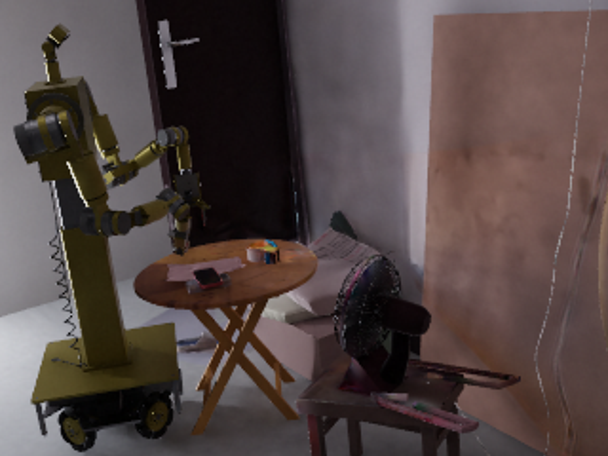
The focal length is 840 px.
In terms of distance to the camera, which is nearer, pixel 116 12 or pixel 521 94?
pixel 521 94

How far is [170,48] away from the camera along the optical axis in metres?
3.28

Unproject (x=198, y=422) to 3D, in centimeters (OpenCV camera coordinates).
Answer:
(-38.0, 70.2, 301.4)

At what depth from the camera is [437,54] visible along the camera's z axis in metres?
2.90

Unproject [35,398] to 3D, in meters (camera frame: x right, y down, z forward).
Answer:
(-0.908, 0.574, 2.809)

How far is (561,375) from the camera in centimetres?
260.4

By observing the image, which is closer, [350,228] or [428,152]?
[428,152]

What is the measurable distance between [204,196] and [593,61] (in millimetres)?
1734

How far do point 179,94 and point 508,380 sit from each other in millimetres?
1738

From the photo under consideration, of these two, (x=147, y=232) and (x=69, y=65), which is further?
(x=147, y=232)

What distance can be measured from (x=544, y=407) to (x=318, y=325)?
0.97 m

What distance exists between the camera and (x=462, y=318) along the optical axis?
9.681 ft

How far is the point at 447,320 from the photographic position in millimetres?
3020

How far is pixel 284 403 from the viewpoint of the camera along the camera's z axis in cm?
304.0

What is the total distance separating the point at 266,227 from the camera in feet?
12.80

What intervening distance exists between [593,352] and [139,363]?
1525 millimetres

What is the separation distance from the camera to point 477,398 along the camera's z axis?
115.48 inches
